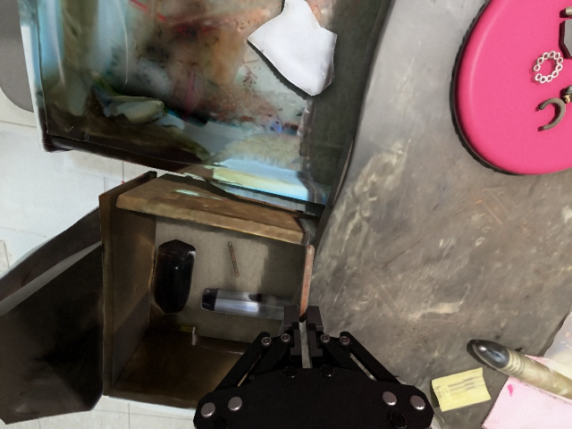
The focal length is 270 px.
In this picture, how far from the camera is the black case at (181, 259)? Use millimetres.
306
Which one is closer up, the surface at (358, 99) or the silver pocket torch at (232, 305)?
surface at (358, 99)
From the camera, how far is the small rod at (304, 285)? Use millimetres.
157
How far does the camera sit from the white scrap at (300, 56)? Use millimetres.
229
camera to the ribbed cylinder at (561, 387) longer than camera to the pink disc at (504, 114)?
Yes.
Give me the depth of the surface at (371, 331). Use millimetres.
234
